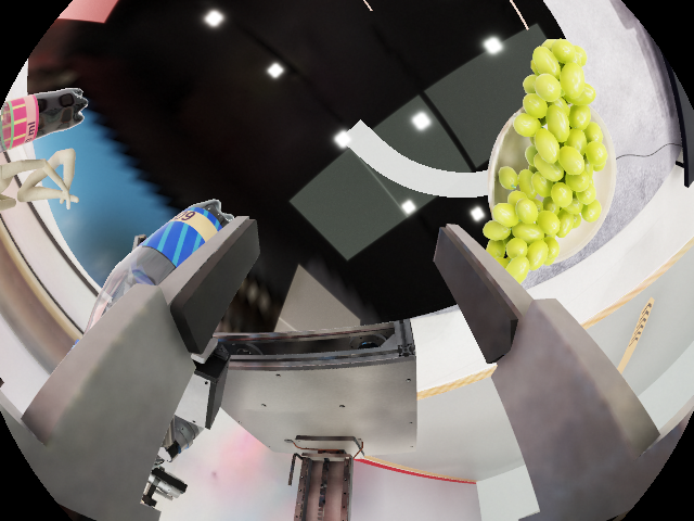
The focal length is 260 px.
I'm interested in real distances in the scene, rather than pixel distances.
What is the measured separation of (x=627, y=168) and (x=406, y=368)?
1.031 meters

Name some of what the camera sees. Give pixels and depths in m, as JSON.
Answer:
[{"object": "beige figurine", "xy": [66, 195], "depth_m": 0.242}]

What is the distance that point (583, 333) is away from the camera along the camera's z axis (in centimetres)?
2.8

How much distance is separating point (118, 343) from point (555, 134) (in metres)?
0.249

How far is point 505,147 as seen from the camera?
0.216 m

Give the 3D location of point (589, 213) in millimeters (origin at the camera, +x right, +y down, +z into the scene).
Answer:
(215, -42, 157)

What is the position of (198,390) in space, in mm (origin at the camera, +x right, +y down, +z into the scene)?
(-139, 122, 196)

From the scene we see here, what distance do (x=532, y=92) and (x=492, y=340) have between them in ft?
0.692

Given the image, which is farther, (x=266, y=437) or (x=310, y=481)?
(x=266, y=437)

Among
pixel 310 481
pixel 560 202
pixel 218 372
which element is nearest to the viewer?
pixel 560 202

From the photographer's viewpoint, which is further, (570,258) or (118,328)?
(570,258)

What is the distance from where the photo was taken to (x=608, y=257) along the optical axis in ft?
2.237

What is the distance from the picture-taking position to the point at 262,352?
0.609m

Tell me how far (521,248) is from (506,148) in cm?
11.0

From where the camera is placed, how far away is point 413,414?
1.659 feet

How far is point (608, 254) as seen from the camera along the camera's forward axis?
67.5cm

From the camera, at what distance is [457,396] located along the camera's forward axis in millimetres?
1146

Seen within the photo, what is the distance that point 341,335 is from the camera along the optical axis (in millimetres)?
514
